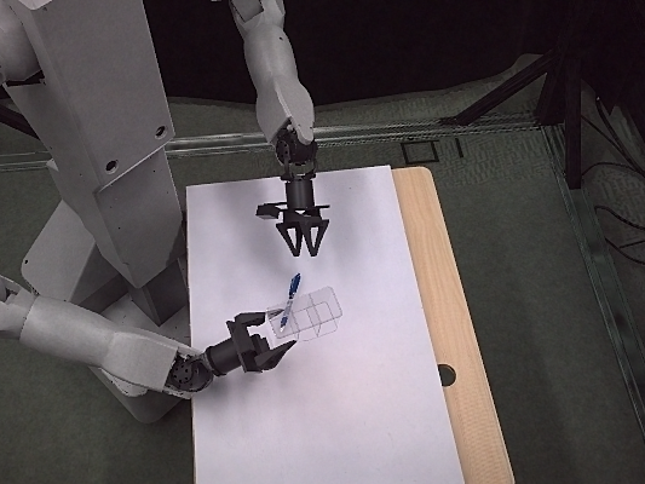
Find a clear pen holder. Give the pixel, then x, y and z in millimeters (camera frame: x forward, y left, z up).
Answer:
[314,310], at (1345, 15, -121)

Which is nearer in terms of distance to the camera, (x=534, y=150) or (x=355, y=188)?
(x=355, y=188)

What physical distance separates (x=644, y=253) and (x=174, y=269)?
4.952 feet

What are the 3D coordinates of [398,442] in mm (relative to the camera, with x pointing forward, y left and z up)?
(1451, -145, -383)

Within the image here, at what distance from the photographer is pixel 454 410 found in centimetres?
150.9

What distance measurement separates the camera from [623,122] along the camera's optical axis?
2.789 metres

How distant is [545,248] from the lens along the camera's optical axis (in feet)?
8.139

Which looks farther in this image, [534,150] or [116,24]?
[534,150]

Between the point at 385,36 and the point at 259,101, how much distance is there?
1.102m

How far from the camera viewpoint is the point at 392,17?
250.8 centimetres

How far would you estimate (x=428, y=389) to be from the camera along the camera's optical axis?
4.961 feet

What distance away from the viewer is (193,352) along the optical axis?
1.424m

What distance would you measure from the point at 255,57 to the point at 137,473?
118.7 centimetres

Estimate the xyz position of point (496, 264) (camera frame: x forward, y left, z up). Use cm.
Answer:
(244.8, -55.9, -7.2)

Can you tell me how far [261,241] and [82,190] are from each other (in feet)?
1.338

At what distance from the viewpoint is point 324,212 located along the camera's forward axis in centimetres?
176.2

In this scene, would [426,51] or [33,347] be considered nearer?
[33,347]

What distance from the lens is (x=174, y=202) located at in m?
1.737
